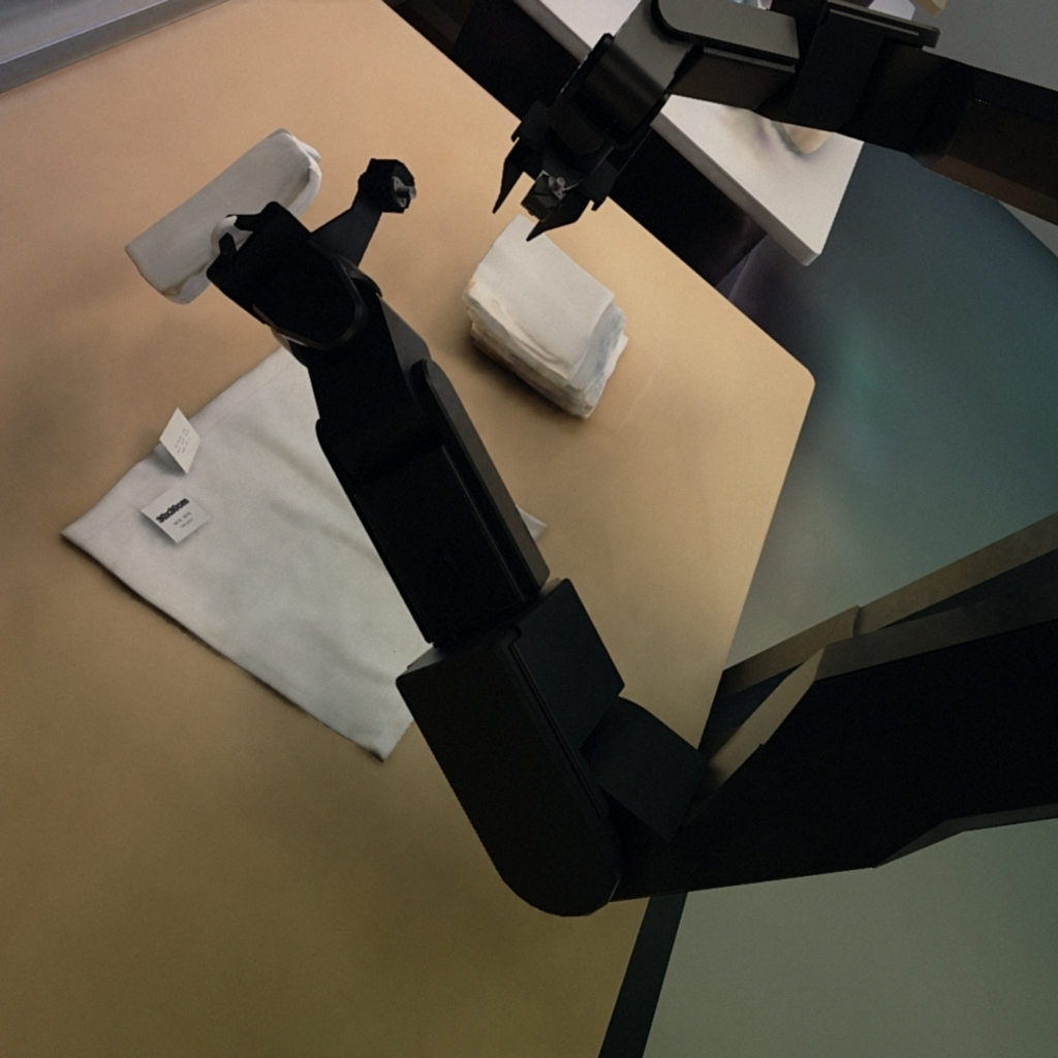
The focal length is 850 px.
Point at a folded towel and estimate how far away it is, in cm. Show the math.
Pixel: (555, 297)
Edge pixels: (485, 254), (589, 346)
Size in the image = sqrt((589 - 485)**2 + (346 - 254)**2) = 139 px
Real size ~ 14.8 cm
Depth = focal length * real size / size in the image = 850 * 14.8 / 139 = 90.5 cm
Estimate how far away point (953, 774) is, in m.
0.38
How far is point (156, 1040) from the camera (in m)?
0.51
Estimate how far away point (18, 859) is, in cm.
52.2
